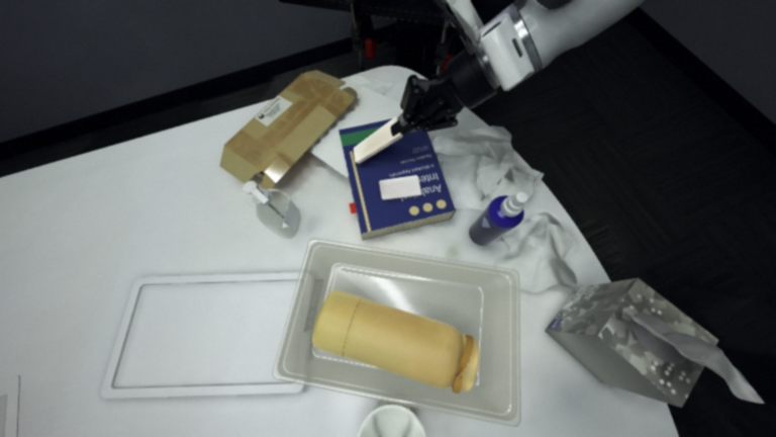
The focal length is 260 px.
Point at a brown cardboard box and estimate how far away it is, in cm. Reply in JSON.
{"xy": [297, 118], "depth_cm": 55.4}
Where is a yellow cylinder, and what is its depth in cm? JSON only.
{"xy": [404, 341], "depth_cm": 37.4}
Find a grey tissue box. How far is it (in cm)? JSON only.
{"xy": [631, 328], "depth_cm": 34.2}
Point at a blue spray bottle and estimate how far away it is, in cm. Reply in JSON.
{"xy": [481, 235], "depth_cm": 46.3}
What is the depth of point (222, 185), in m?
0.571
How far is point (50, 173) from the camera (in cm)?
58.8
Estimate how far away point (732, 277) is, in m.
1.185
